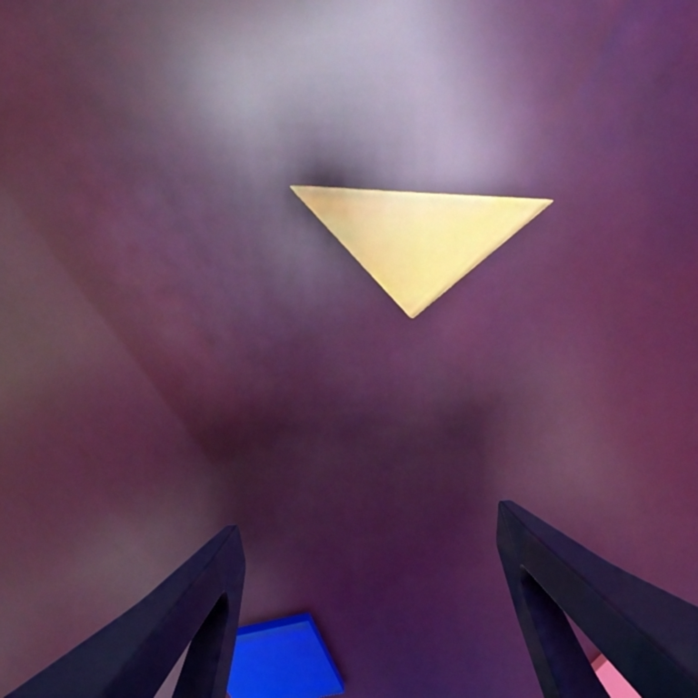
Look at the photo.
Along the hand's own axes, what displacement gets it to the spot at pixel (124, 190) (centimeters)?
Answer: Left by 6.3 cm, up by 8.0 cm, forward by 3.5 cm
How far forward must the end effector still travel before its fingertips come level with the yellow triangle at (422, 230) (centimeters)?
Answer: 3.2 cm
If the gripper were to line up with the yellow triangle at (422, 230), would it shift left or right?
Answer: Right
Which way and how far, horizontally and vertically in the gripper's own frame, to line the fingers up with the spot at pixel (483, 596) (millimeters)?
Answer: Right by 50 mm, down by 73 mm
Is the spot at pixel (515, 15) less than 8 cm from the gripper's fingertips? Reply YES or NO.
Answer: NO
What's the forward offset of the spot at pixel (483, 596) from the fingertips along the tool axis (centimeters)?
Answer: 4.1 cm
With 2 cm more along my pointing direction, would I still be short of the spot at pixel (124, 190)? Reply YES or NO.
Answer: YES
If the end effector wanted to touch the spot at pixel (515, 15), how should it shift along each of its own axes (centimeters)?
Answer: Right by 3.4 cm, up by 11.8 cm, forward by 3.5 cm
